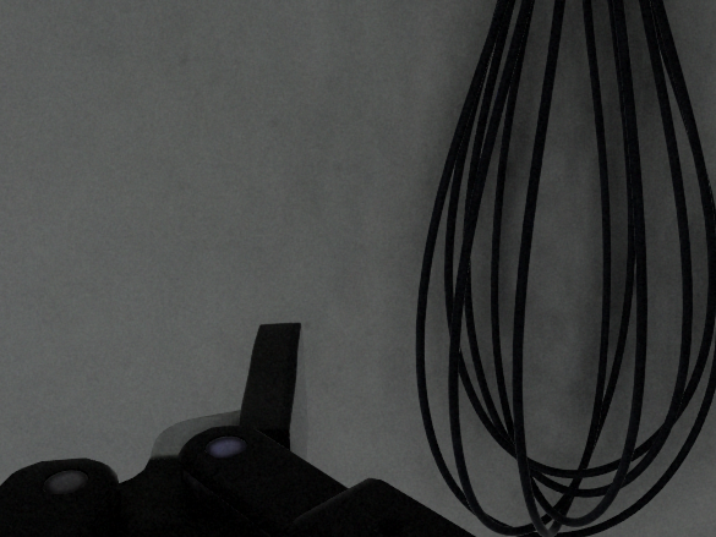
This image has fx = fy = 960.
Operator: How far back from the lens is the black whisk near (503, 12)? Report lengths in cm. A rough figure will do.
Robot: 17
Operator: What's the range from the camera to point (197, 306)? Report lengths in cm. A rough figure will do.
Robot: 22
Operator: Say how far point (507, 154) is from the black whisk near (503, 12). Report lengths in cm. A rough figure will do.
Robot: 4
Operator: Checking: how far is point (711, 507) from my camera right now? Report lengths in cm. A rough figure will do.
Robot: 24
